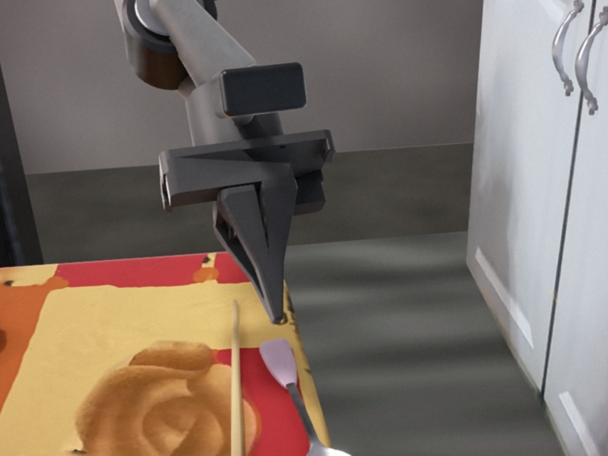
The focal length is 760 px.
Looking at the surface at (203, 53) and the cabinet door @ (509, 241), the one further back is the cabinet door @ (509, 241).
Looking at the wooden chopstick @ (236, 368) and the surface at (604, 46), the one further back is the surface at (604, 46).
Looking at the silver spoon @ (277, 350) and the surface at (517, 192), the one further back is the surface at (517, 192).
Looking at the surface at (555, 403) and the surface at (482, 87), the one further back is the surface at (482, 87).
